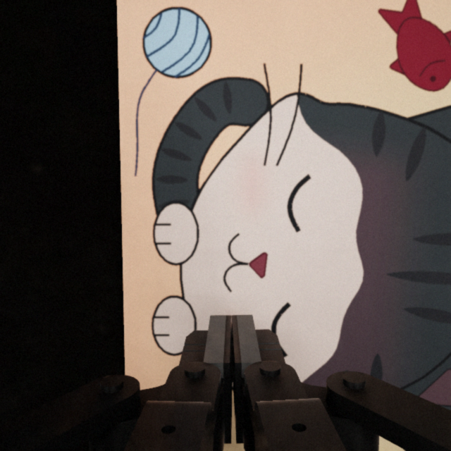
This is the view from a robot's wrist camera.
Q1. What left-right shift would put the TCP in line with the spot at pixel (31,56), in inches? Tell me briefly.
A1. Estimate: 3.1 inches to the left.

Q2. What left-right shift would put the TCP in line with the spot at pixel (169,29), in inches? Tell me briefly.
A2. Estimate: 1.0 inches to the left.

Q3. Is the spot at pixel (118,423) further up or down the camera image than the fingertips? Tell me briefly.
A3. In the camera image, the spot at pixel (118,423) appears further down.

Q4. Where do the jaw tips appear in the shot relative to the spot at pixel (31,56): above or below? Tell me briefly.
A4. In the shot, the jaw tips are below the spot at pixel (31,56).

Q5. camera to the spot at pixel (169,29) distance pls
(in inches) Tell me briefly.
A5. Maybe 7.4 inches.

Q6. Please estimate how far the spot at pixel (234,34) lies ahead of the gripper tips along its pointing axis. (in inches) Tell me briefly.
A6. 2.2 inches along the approach axis.

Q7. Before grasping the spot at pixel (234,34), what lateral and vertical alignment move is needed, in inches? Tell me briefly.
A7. Slide 0.0 inches to the right and 4.2 inches up.

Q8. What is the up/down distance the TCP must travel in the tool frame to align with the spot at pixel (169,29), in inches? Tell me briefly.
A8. I'd say 4.2 inches up.

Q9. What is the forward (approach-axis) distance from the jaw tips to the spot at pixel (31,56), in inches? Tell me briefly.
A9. Looks like 2.3 inches.

